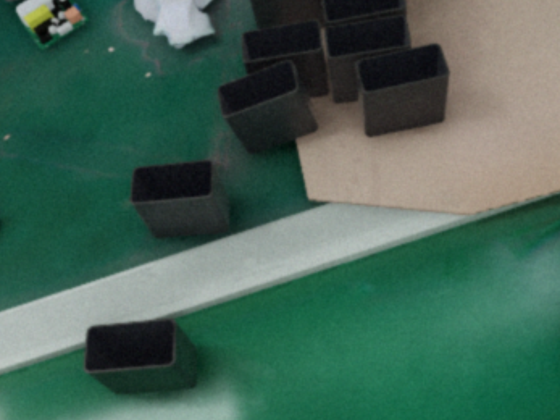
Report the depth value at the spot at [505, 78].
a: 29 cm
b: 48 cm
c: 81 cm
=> b: 48 cm
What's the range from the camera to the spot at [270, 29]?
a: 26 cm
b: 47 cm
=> b: 47 cm
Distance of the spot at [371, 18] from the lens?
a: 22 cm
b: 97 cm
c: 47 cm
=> c: 47 cm
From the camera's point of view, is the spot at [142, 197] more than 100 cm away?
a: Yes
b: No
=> b: No
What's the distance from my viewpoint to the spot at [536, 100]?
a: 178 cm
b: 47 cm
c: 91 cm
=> b: 47 cm
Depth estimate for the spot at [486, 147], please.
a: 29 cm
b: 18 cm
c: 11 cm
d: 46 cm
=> d: 46 cm
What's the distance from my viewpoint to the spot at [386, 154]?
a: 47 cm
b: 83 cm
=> a: 47 cm
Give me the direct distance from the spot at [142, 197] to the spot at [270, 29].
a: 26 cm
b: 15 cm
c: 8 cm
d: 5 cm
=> b: 15 cm
